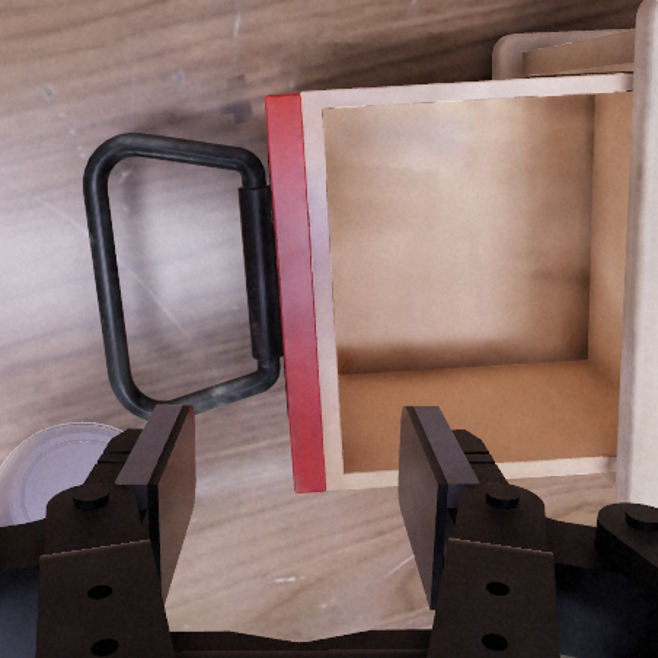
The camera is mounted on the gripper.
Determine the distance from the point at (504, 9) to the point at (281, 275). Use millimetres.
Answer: Approximately 149 mm.
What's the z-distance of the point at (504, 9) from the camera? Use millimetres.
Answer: The camera is 284 mm from the point at (504, 9).
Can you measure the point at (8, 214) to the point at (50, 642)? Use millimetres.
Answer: Around 235 mm.
